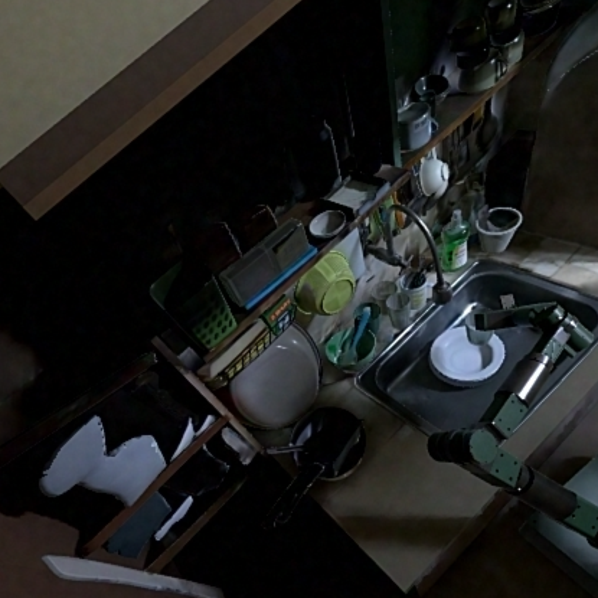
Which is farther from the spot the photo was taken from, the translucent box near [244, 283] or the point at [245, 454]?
Between the translucent box near [244, 283] and the point at [245, 454], the object deeper in the scene is the point at [245, 454].
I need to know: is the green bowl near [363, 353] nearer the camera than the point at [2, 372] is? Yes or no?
no
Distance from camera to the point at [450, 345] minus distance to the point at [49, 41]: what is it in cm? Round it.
Depth-wise, the point at [450, 345] exceeds the point at [49, 41] by 71 centimeters.
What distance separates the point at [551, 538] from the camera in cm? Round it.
The depth of the point at [551, 538] is 131 centimeters.
